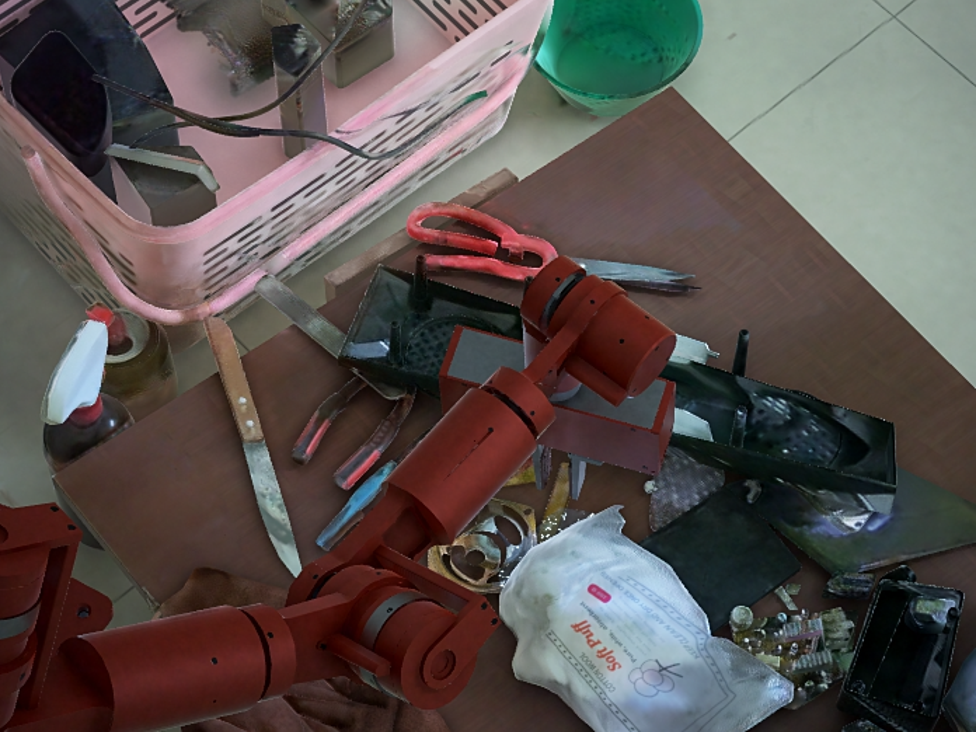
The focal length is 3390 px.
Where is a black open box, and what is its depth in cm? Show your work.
Location: (892, 662)
Edges: (882, 724), (931, 584)
Span in pixels = √((931 - 882)² + (724 - 584)²) = 148 px
Actual span ≈ 11.2 cm
Depth = focal length × actual span / span in pixels = 3390 × 11.2 / 148 = 256.5 cm
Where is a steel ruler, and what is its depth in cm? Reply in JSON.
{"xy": [274, 292], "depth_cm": 270.4}
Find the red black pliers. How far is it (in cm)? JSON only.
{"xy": [362, 462], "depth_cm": 260.0}
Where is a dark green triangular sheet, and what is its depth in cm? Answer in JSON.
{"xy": [926, 527], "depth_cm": 257.0}
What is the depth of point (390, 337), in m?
2.618
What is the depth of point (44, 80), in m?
2.773
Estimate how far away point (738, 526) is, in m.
2.574
